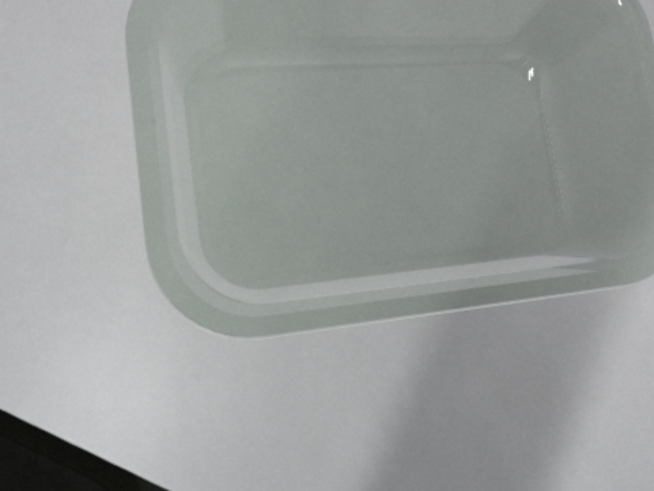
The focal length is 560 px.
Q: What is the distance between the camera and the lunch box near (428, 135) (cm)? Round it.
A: 19 centimetres
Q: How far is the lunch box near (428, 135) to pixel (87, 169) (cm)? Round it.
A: 11 centimetres
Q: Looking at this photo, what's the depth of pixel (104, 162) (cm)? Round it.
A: 17 centimetres
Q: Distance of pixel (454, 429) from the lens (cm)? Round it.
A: 18 centimetres
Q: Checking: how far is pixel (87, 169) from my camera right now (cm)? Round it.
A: 17 centimetres
